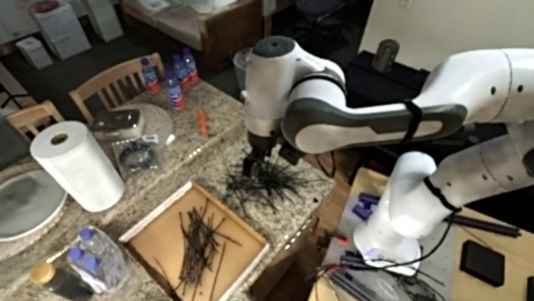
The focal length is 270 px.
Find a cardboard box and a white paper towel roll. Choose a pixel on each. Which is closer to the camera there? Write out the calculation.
Cardboard box: pixel (151, 232), depth ≈ 98.7 cm
White paper towel roll: pixel (83, 172), depth ≈ 77.7 cm
Compare the depths: 77.7 < 98.7
Closer to the camera: white paper towel roll
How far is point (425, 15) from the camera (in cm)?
155.8
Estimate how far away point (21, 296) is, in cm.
81.4
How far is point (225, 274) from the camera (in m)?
0.889
